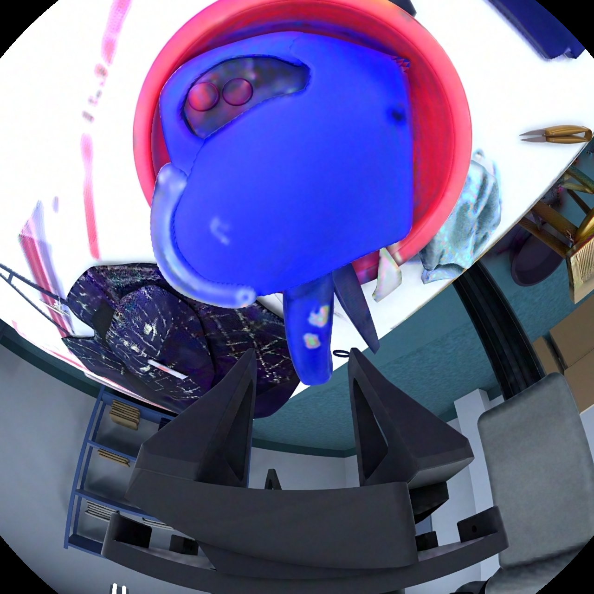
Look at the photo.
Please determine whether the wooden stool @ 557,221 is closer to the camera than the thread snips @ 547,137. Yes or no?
no
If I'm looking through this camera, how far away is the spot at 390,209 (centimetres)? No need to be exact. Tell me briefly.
The spot at 390,209 is at a depth of 12 centimetres.
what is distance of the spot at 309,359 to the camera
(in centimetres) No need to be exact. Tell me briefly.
Along the camera's viewing axis, the spot at 309,359 is 17 centimetres out.
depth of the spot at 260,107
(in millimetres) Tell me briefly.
The spot at 260,107 appears at a camera distance of 90 millimetres.
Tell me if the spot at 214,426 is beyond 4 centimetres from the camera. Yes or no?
yes
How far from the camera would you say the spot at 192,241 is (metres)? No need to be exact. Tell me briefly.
The depth of the spot at 192,241 is 0.11 metres.
